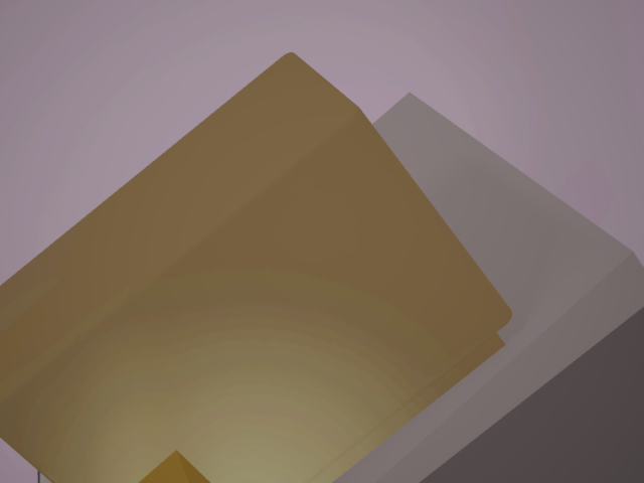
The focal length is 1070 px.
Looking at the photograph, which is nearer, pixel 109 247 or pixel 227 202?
pixel 227 202

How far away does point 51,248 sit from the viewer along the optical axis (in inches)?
33.61

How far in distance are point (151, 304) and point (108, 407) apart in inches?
3.08

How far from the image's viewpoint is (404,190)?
70.4 cm

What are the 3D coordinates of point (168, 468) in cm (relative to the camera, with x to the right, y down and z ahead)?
(-7.0, 10.3, 48.5)

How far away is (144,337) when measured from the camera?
695 millimetres

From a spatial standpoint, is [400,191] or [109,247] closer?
[400,191]

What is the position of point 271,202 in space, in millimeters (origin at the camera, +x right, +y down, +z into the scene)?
(-33, -25, 684)

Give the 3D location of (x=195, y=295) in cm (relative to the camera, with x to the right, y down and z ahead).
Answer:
(-8.2, 3.5, 69.4)

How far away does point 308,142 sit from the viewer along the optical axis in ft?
2.254

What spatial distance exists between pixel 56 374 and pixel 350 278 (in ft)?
0.664

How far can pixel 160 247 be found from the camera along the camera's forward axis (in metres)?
0.711

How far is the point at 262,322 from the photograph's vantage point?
0.713 meters

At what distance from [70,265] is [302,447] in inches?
8.62

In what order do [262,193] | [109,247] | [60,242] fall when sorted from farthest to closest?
[60,242] → [109,247] → [262,193]

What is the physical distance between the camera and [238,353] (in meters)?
0.717

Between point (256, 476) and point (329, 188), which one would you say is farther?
point (256, 476)

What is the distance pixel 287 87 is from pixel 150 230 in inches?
5.92

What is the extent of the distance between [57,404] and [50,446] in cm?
3.2

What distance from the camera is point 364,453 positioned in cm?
77.1

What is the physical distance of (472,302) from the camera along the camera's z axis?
2.454ft

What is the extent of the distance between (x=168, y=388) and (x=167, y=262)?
0.296 feet

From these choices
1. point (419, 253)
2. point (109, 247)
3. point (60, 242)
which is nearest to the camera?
point (419, 253)
